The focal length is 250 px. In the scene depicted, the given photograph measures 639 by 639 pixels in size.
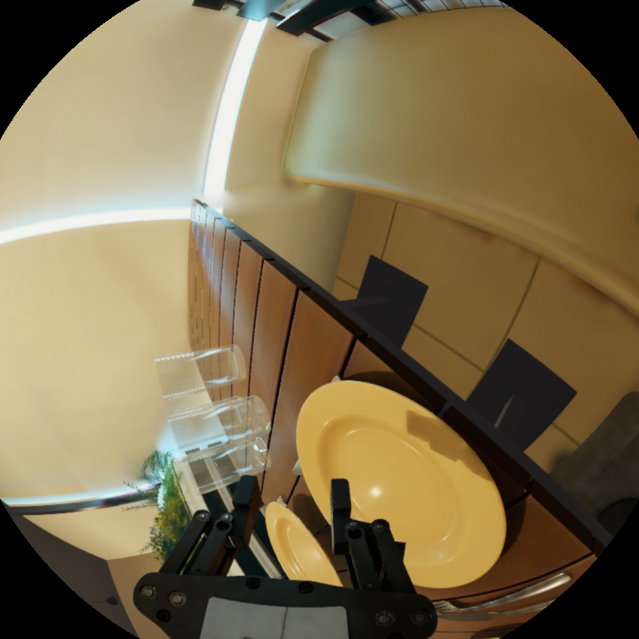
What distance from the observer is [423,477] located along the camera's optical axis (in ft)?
0.488

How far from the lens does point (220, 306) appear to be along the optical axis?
0.500 m

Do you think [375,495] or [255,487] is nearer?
[255,487]

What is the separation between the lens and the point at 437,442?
12.3cm

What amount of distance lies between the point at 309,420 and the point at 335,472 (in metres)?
0.070

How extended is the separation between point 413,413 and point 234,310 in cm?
36.4

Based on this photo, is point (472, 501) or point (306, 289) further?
point (306, 289)

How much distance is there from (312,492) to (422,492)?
15.0 cm

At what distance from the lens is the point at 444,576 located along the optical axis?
0.359 feet

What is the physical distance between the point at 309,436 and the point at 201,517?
6.89 inches

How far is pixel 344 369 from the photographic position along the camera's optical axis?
219 mm

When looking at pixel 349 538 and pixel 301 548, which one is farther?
pixel 301 548

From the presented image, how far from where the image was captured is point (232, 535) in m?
0.067

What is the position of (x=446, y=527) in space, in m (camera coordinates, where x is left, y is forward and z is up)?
(-0.098, 0.131, -0.161)

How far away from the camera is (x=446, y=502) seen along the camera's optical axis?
0.435 ft

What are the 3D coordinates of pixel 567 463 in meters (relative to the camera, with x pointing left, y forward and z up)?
(-0.762, 0.413, -0.442)

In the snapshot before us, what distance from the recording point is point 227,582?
0.142ft
